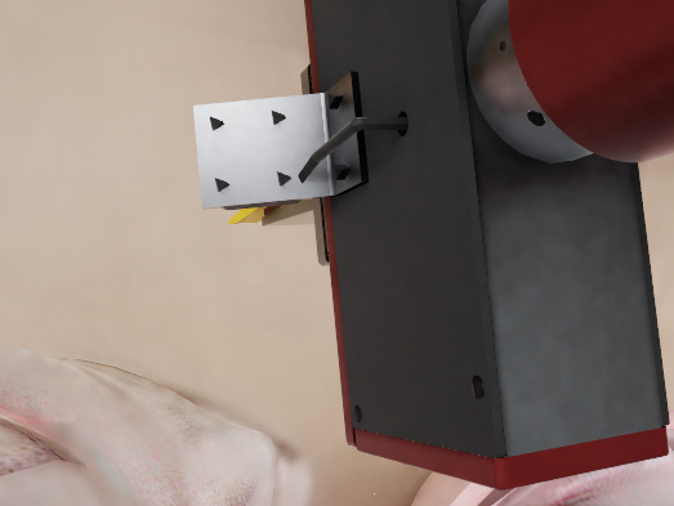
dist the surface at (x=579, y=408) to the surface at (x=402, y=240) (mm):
51
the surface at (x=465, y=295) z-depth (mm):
150
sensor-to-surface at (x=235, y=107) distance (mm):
205
